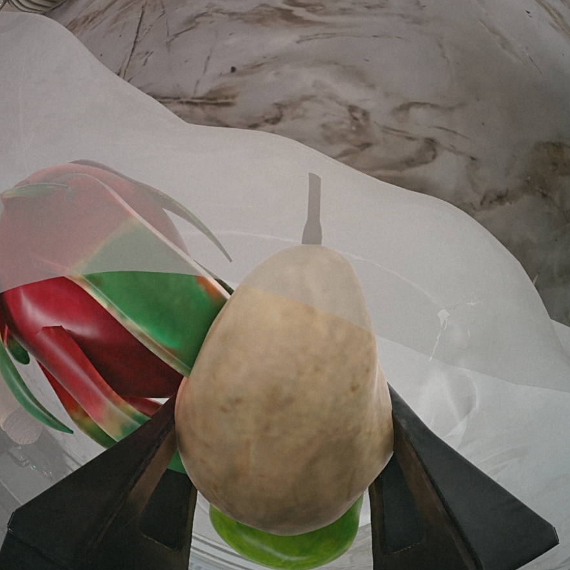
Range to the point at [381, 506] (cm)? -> 7.1
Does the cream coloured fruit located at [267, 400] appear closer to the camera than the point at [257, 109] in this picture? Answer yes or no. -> yes
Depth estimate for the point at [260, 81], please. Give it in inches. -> 4.6
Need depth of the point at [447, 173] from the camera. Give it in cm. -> 11.1
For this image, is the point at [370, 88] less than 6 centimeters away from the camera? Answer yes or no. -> no
